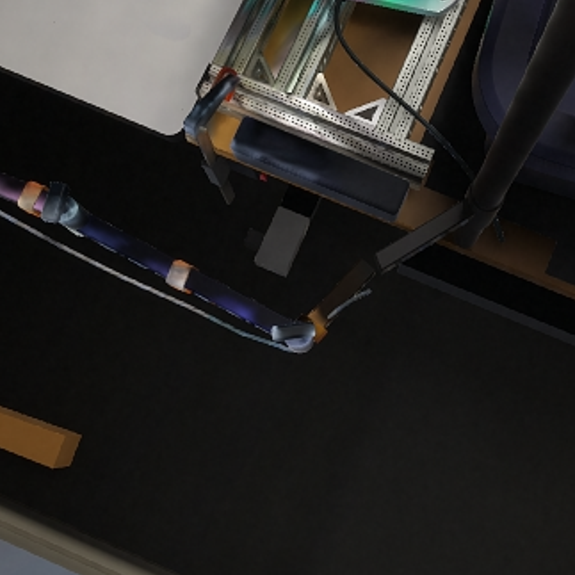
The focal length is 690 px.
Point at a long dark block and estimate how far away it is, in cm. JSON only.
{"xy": [246, 146], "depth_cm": 75.6}
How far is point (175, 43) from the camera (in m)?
0.83
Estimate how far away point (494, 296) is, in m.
1.31
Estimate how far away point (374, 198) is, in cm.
75.0
